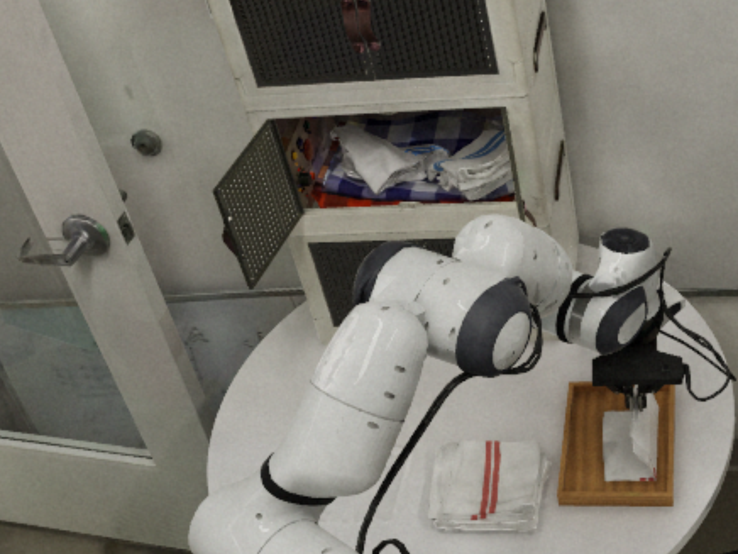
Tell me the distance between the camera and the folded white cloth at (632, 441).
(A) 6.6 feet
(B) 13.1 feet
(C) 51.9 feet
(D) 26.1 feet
A
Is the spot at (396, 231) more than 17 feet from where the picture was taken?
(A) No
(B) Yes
A
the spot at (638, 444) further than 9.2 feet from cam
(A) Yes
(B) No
B
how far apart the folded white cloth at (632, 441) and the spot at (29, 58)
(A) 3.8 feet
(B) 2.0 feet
A
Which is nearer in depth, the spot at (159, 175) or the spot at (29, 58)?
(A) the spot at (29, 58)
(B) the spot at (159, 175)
A
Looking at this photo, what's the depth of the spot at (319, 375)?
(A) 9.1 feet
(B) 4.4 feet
B
